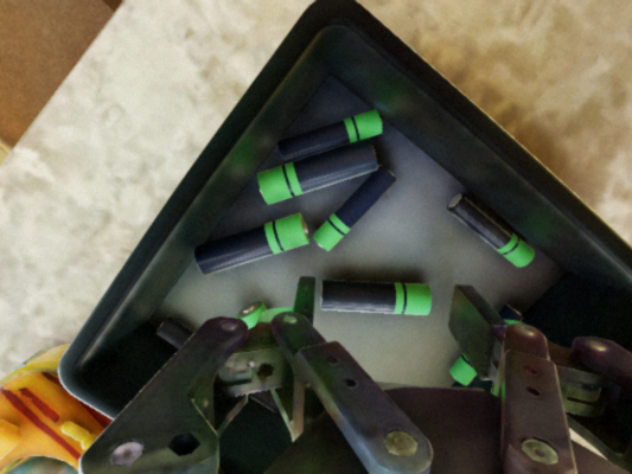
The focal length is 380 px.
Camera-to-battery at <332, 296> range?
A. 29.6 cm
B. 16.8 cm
B.
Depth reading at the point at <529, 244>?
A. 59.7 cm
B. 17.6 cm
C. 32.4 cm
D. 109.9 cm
B.
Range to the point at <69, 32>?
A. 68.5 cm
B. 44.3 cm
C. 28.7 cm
A.
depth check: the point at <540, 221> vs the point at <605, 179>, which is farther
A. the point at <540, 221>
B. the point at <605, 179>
B.
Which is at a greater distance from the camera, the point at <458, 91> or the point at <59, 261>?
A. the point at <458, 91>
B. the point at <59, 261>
B.
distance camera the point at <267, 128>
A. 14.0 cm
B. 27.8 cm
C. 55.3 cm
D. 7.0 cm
A.
